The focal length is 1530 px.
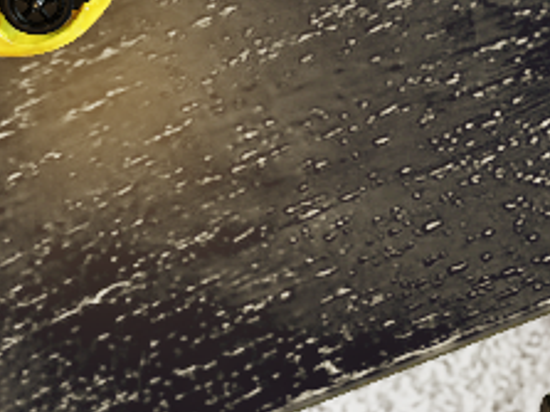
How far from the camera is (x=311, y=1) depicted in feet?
0.83

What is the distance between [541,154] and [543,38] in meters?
0.02

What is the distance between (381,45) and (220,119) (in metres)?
0.03

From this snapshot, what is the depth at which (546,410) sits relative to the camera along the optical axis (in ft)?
0.39

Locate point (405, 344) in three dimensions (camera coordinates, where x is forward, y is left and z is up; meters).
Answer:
(0.290, -0.025, -0.026)

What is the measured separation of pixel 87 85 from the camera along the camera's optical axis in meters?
0.26

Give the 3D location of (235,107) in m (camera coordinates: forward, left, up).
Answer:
(0.262, 0.007, 0.017)

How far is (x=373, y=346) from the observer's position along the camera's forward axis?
0.950 feet

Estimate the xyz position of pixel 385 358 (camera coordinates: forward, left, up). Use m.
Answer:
(0.291, -0.021, -0.029)

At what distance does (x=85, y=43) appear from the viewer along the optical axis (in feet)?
0.83

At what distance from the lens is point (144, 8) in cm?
25.1

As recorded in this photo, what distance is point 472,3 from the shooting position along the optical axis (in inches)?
10.12

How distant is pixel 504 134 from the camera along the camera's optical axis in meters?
0.27

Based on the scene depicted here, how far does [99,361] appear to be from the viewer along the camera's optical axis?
28.4 centimetres
